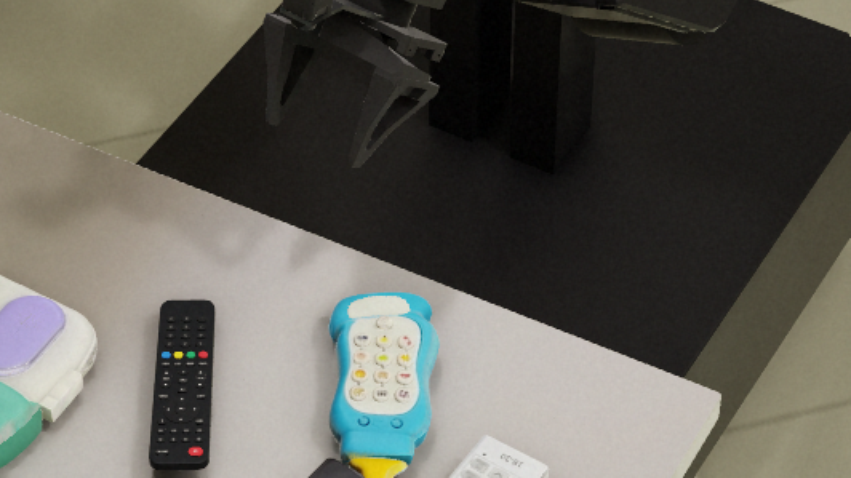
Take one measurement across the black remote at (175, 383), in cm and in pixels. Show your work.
Physical size ≈ 4.1 cm
Opposite edges: (153, 382), (212, 386)
Apparent size = sqrt((212 - 153)^2 + (386 - 382)^2) = 59 px
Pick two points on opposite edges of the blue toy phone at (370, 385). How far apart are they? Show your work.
Physical size ≈ 6.3 cm
Opposite edges: (336, 385), (428, 385)
Apparent size = 428 - 336 = 92 px
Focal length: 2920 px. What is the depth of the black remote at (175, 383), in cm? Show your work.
Depth = focal length * physical size / apparent size = 2920 * 4.1 / 59 = 202.9 cm
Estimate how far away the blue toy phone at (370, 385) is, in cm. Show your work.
Depth = focal length * physical size / apparent size = 2920 * 6.3 / 92 = 200.0 cm
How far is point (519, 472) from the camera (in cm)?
194.6
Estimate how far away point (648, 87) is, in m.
3.022
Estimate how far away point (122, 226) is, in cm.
215.2
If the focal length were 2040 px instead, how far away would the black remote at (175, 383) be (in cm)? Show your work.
Depth = focal length * physical size / apparent size = 2040 * 4.1 / 59 = 141.8 cm
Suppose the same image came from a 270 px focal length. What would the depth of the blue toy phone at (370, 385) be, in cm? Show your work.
Depth = focal length * physical size / apparent size = 270 * 6.3 / 92 = 18.5 cm
